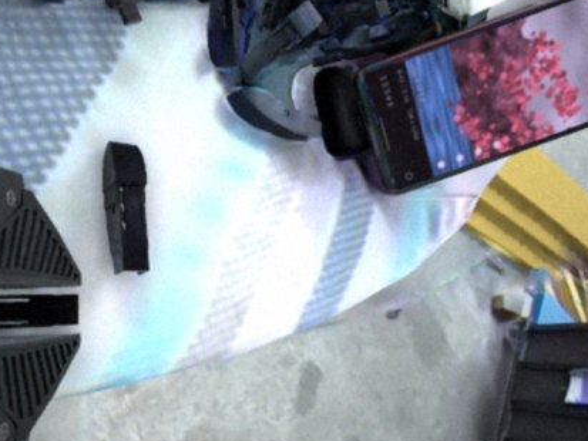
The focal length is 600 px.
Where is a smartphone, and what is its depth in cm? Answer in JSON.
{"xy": [467, 80], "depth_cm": 32.0}
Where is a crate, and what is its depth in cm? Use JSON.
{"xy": [578, 374], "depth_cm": 148.8}
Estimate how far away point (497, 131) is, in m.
0.332
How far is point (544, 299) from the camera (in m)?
1.778
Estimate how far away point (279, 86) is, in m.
0.300
